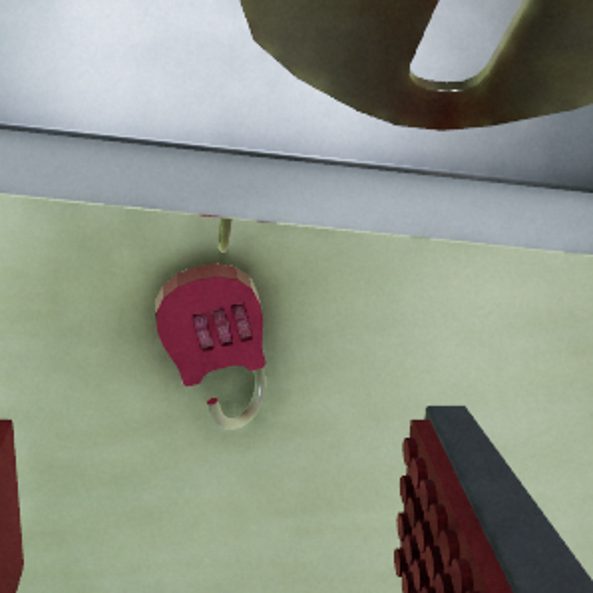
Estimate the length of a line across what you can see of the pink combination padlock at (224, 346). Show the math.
True size ≈ 2.7 cm
Edge pixels: (169, 355), (262, 340)
Size in pixels = √((262 − 169)² + (355 − 340)²) = 94 px
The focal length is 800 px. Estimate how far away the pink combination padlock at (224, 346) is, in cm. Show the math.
Depth = focal length × true size ÷ size in pixels = 800 × 2.7 ÷ 94 = 23.0 cm
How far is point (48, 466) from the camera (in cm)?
25.1
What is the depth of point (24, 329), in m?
0.241
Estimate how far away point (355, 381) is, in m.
0.247
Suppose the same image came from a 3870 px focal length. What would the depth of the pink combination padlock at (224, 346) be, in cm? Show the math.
Depth = focal length × true size ÷ size in pixels = 3870 × 2.7 ÷ 94 = 111.2 cm
